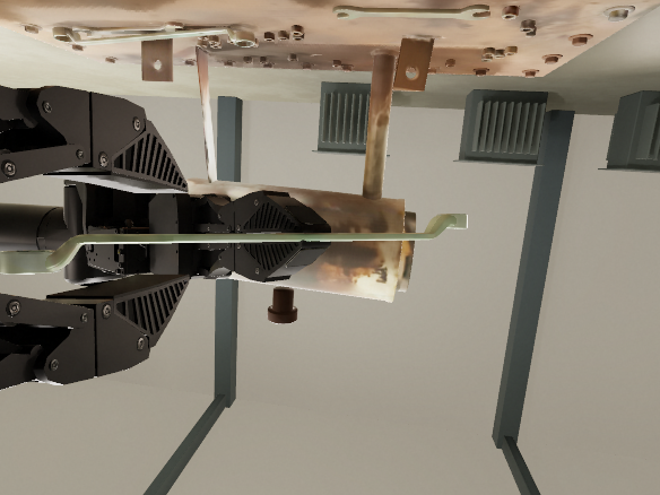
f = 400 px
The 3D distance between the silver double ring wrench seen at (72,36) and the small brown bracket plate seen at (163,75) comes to 13.1 centimeters.
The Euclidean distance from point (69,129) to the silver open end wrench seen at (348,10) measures 37.7 centimeters.
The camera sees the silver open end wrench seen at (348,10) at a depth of 41.1 centimeters.
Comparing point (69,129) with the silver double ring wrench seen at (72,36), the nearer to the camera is point (69,129).
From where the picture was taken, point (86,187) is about 40.9 centimeters away.
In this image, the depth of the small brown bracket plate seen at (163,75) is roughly 54.5 centimeters.
